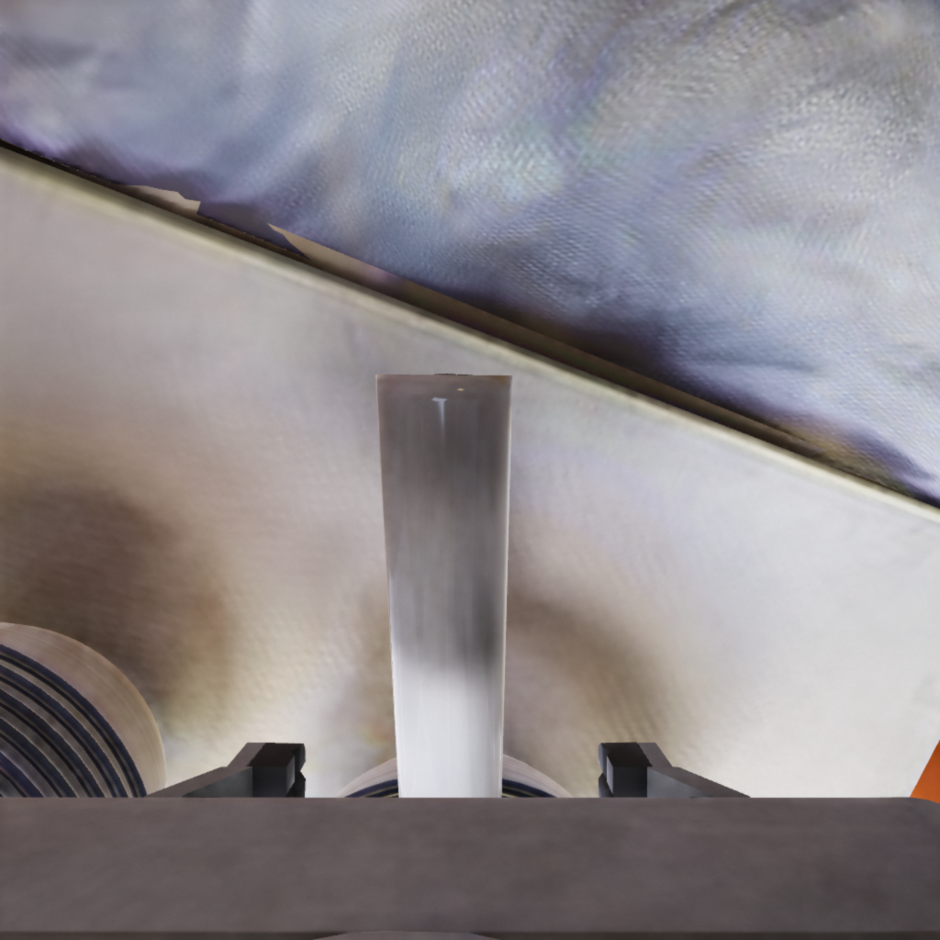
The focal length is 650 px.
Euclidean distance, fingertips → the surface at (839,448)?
27.3 cm.

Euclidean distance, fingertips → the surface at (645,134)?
31.1 cm.

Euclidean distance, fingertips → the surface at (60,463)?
26.6 cm.

